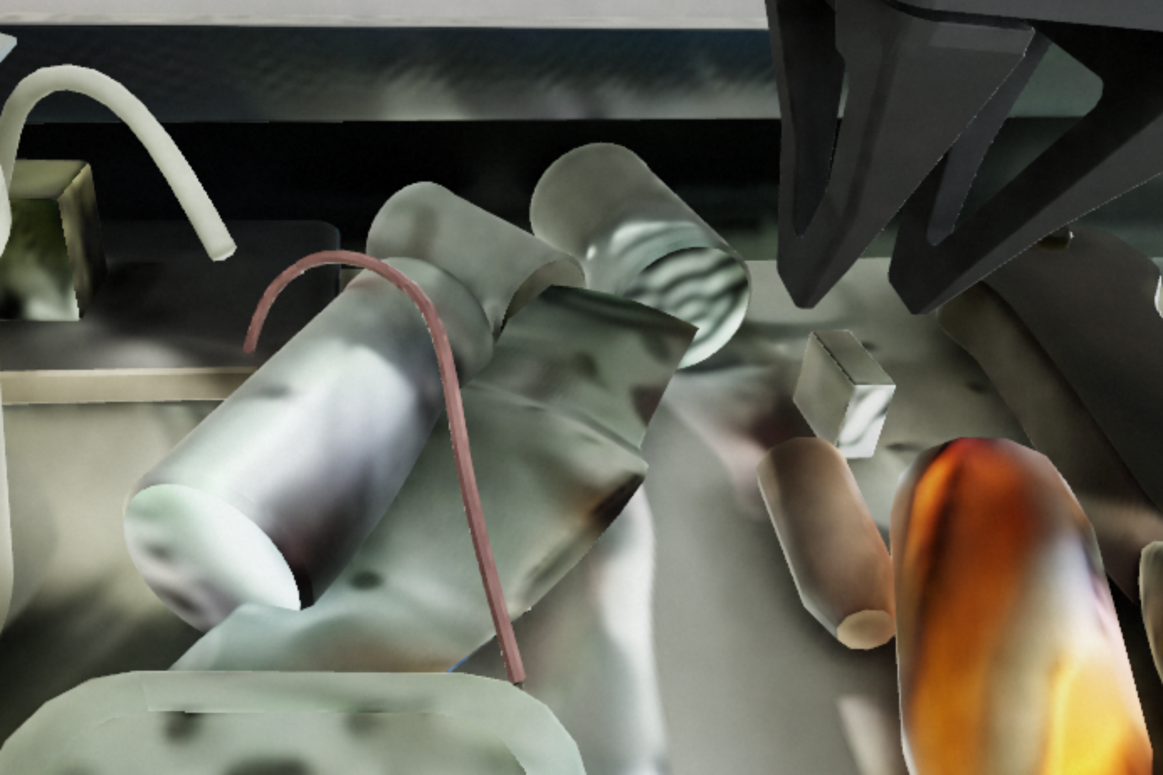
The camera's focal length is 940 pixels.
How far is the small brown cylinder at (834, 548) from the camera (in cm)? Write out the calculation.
Physical size ≈ 4.2 cm
Opposite edges: (792, 438), (872, 647)
Apparent size = √((872 − 792)² + (647 − 438)²) = 224 px
Distance = focal length × physical size / apparent size = 940 × 4.2 / 224 = 17.6 cm
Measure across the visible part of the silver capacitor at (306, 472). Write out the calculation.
Physical size ≈ 3.4 cm
Opposite edges: (233, 393), (367, 537)
Apparent size = √((367 − 233)² + (537 − 393)²) = 197 px
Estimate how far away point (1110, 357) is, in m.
0.20
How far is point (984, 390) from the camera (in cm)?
23.7
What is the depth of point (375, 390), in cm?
16.9
